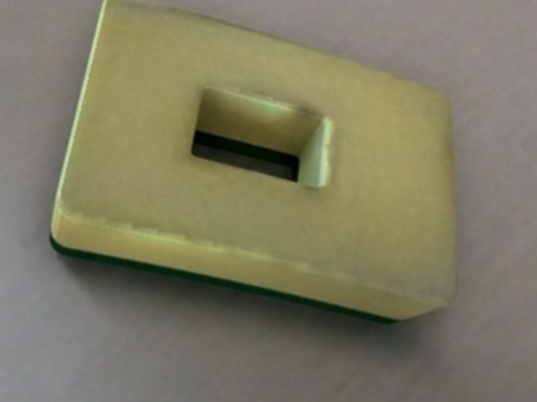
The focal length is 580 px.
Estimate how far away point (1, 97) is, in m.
0.162
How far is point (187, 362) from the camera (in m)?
0.143
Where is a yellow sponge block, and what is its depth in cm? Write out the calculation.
Position in the image: (361, 255)
Edges: (74, 119), (454, 201)
Size in the image = √((454 − 74)² + (201 − 119)²) = 389 px
True size ≈ 9.7 cm
Distance from the camera = focal length × true size / size in the image = 580 × 9.7 / 389 = 14.5 cm
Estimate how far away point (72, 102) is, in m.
0.167
